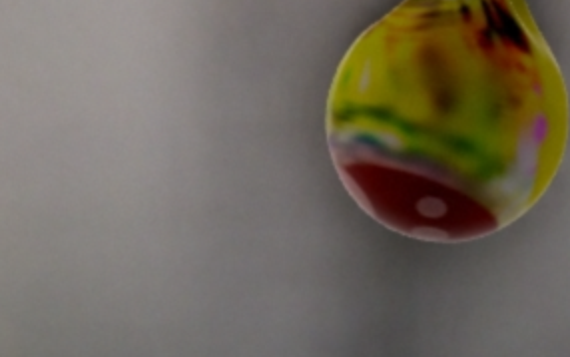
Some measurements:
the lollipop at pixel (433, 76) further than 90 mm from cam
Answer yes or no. yes
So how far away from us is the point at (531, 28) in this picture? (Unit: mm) 147 mm from the camera.
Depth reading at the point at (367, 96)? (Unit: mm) Maybe 142 mm.
